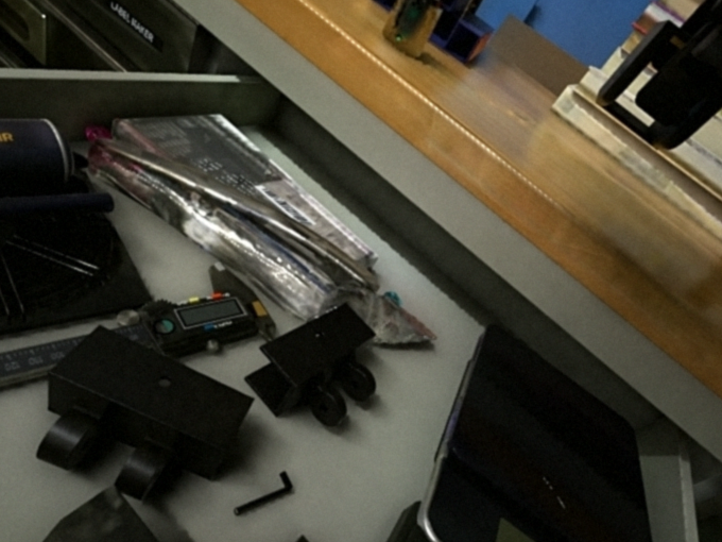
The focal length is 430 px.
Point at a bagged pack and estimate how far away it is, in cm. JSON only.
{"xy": [251, 225], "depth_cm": 31.3}
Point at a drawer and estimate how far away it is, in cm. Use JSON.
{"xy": [150, 29], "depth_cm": 41.3}
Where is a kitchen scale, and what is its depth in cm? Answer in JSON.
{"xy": [567, 506], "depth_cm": 26.4}
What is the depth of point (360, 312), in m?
0.311
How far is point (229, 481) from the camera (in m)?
0.217
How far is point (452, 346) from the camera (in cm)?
37.7
